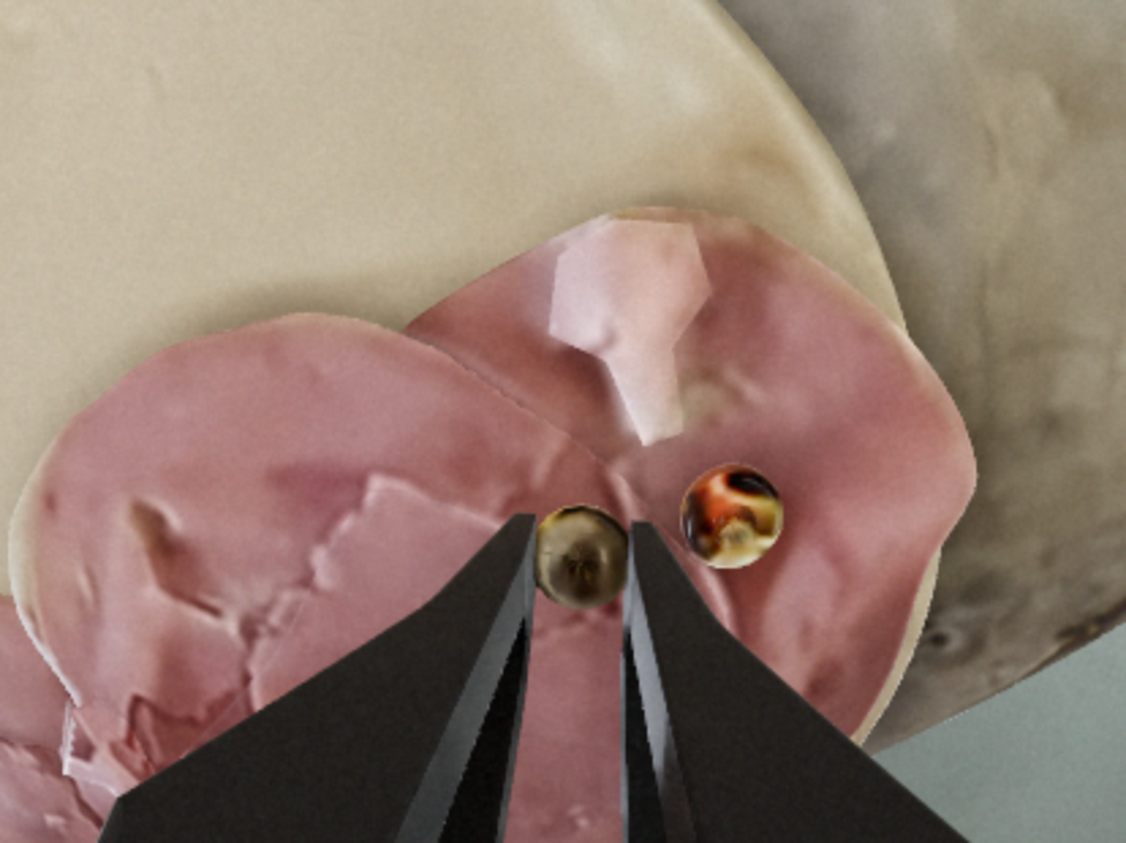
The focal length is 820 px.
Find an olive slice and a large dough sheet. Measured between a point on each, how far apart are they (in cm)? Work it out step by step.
Olive slice: pixel (575, 534), depth ≈ 11.3 cm
Large dough sheet: pixel (205, 101), depth ≈ 12.7 cm
Offset across the image ≈ 9.8 cm
Depth offset = 12.7 − 11.3 = 1.4 cm
Distance = √(offset across the image² + depth offset²) = √(9.8² + 1.4²) = 9.9 cm
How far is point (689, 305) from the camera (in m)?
0.131
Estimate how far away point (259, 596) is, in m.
0.148
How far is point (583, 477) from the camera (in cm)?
14.1
